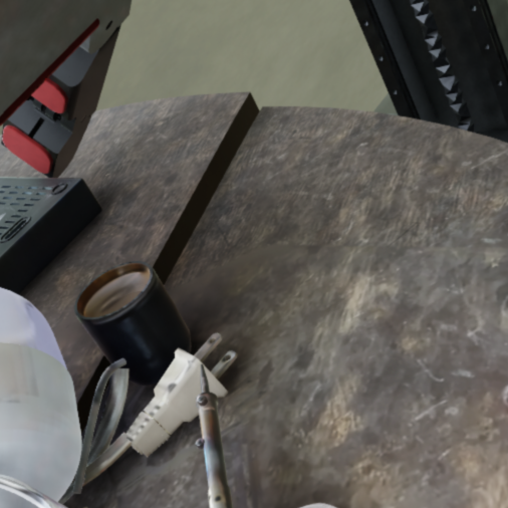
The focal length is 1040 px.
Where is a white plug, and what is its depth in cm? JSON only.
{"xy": [169, 392], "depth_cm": 43.7}
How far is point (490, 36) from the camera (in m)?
0.949
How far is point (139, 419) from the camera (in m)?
0.439
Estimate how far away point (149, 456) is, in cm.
44.3
